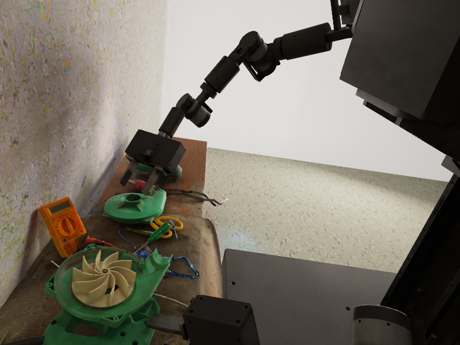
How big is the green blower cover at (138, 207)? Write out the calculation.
Physical size: about 17.7 cm
Opposite edges: (102, 212), (164, 205)
Apparent size = sqrt((164 - 102)^2 + (212 - 205)^2) = 62 px
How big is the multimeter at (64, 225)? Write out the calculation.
Physical size: about 12.1 cm
Opposite edges: (53, 202), (77, 250)
Apparent size = sqrt((77 - 53)^2 + (250 - 202)^2) = 54 px
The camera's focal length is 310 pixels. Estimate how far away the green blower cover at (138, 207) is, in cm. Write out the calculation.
Distance from the camera = focal length * physical size / apparent size = 310 * 17.7 / 62 = 88.5 cm
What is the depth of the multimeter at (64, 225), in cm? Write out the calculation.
Distance from the camera = focal length * physical size / apparent size = 310 * 12.1 / 54 = 69.5 cm
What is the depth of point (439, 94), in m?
0.36
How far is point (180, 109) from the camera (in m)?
0.94
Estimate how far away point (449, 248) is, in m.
0.62
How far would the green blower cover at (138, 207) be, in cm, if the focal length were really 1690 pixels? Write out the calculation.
Distance from the camera = focal length * physical size / apparent size = 1690 * 17.7 / 62 = 482.5 cm
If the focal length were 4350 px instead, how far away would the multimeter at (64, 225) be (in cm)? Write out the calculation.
Distance from the camera = focal length * physical size / apparent size = 4350 * 12.1 / 54 = 974.7 cm
